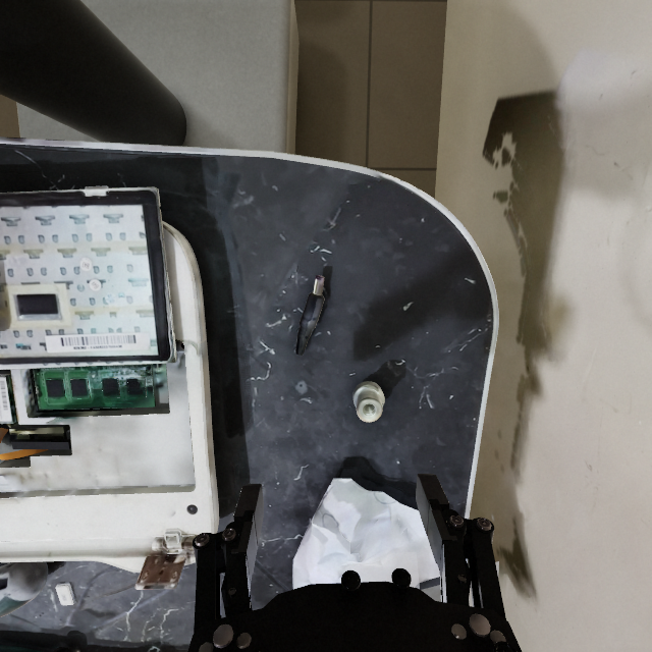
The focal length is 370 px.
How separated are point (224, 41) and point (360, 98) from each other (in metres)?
0.37

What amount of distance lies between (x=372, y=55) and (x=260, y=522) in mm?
1011

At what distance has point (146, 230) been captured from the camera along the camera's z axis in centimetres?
19.4

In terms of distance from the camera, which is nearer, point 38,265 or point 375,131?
point 38,265

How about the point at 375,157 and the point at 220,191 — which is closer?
the point at 220,191

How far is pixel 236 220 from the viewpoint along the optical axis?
0.22 meters

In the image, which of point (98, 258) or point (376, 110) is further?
point (376, 110)

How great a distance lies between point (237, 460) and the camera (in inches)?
9.97

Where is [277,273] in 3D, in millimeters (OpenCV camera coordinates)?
(-30, -32, 227)

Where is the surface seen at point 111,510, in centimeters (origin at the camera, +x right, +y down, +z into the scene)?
(-13.3, 11.5, 22.8)

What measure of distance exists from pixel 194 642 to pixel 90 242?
0.605 ft

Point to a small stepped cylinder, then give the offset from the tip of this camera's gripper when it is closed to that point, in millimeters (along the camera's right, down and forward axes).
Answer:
(369, 399), offset (19, -33, 46)

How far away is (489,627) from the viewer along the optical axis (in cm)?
9.9

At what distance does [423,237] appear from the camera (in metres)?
0.22

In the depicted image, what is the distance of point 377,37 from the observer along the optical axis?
0.85 m

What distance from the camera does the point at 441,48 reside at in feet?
2.81

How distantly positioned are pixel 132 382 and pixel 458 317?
0.21 metres

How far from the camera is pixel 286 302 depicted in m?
0.23
